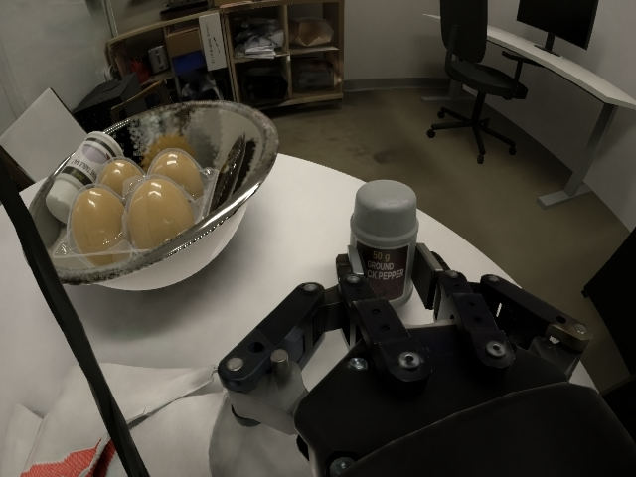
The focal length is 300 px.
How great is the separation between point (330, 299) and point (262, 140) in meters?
0.12

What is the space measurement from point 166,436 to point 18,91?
45.56 inches

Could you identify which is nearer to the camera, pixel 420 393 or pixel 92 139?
pixel 420 393

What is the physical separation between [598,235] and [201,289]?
6.430 ft

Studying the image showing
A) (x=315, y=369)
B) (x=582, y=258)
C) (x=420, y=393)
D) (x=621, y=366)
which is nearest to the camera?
(x=420, y=393)

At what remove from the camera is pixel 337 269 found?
145 mm

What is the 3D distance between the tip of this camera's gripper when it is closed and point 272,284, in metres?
0.08

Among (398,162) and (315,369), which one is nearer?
(315,369)

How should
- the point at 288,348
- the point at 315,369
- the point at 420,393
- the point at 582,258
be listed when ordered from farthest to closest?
the point at 582,258 > the point at 315,369 > the point at 288,348 > the point at 420,393

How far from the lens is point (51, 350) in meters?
0.16

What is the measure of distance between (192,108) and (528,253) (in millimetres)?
1399

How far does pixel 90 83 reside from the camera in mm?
1074

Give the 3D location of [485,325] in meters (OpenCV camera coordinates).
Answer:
(0.053, 0.028, 0.083)

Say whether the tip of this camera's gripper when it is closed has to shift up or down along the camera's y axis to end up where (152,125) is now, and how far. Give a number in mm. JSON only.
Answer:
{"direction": "up", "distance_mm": 119}

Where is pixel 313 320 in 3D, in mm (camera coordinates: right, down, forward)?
(-2, 33, 118)

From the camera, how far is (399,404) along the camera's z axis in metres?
0.07

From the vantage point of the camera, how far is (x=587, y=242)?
115.7 cm

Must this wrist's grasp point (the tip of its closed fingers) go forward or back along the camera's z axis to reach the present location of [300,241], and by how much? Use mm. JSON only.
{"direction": "forward", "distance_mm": 58}

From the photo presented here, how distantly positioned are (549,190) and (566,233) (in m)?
0.36

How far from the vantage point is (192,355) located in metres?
0.17

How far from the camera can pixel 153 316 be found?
18.3 cm

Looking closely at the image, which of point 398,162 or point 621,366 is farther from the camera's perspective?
point 398,162

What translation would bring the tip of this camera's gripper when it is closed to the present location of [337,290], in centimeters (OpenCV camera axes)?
(-2.9, 0.9, -4.3)

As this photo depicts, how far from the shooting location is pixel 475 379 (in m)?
0.07

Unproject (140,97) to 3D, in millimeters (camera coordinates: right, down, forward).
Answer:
(-664, -526, 906)

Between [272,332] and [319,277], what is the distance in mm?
113

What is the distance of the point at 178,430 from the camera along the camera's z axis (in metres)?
0.10
